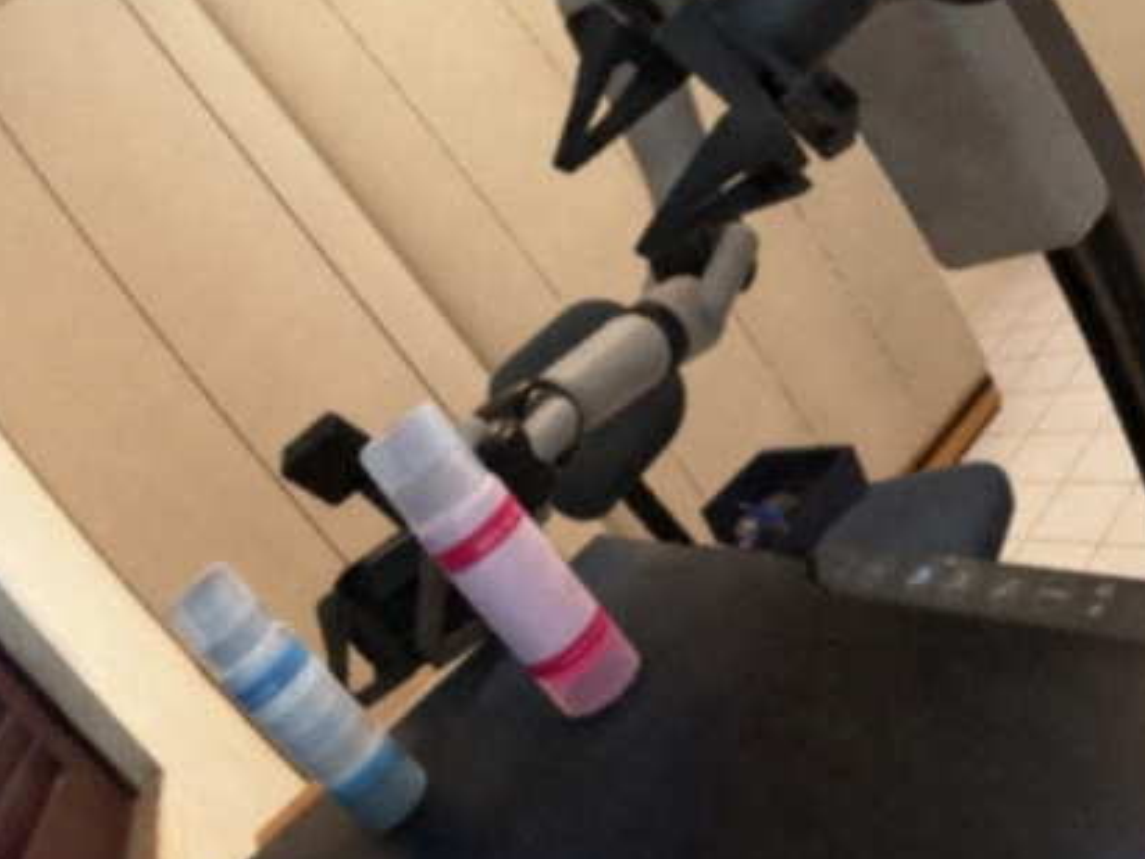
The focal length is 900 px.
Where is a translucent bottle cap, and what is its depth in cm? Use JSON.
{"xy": [421, 446], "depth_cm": 30.7}
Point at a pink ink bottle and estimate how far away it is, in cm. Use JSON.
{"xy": [562, 632], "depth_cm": 32.9}
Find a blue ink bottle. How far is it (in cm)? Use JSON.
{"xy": [323, 729], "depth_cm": 35.3}
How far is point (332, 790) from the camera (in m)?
0.363
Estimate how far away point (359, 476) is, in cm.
47.6
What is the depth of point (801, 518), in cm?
46.1
